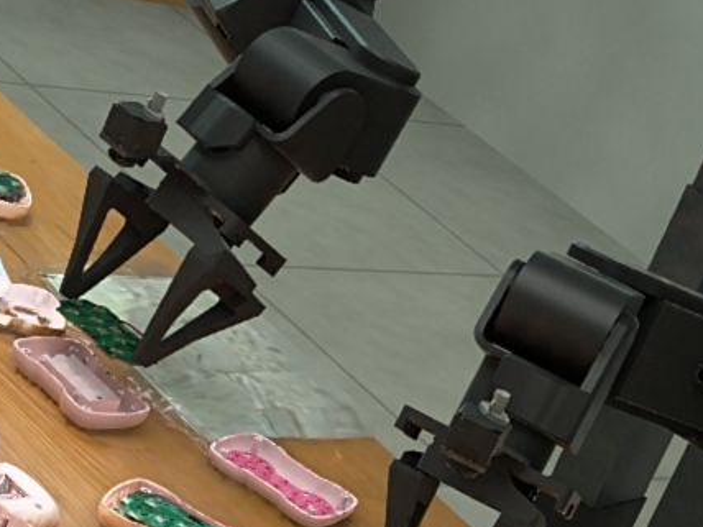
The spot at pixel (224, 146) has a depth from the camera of 1.50 meters.
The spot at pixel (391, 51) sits 1.59 meters from the camera.
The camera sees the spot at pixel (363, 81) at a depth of 1.52 meters.
